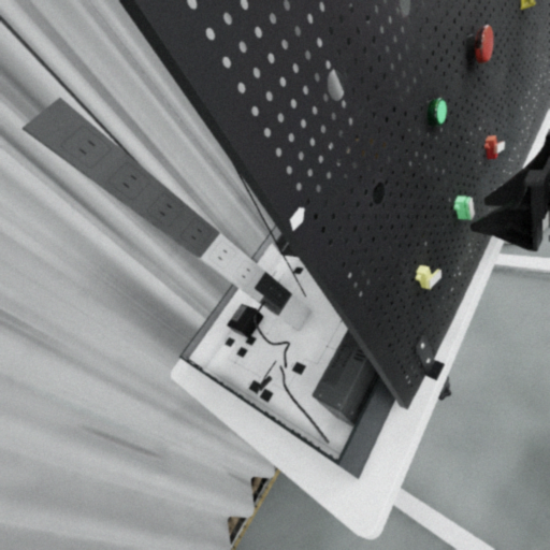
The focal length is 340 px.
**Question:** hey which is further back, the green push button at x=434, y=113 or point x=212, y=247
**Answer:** point x=212, y=247

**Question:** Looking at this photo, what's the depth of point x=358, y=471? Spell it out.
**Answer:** four hundred eighty-seven millimetres

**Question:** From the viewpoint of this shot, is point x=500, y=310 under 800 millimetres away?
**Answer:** no

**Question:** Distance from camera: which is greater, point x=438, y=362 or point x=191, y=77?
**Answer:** point x=438, y=362

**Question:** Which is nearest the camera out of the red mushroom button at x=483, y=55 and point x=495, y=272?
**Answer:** the red mushroom button at x=483, y=55

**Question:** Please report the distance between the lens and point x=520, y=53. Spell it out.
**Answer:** five hundred fifty-eight millimetres

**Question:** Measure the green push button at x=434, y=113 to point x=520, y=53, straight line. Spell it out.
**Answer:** three hundred sixty-three millimetres

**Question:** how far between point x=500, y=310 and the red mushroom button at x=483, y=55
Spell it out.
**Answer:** one thousand two hundred forty-seven millimetres

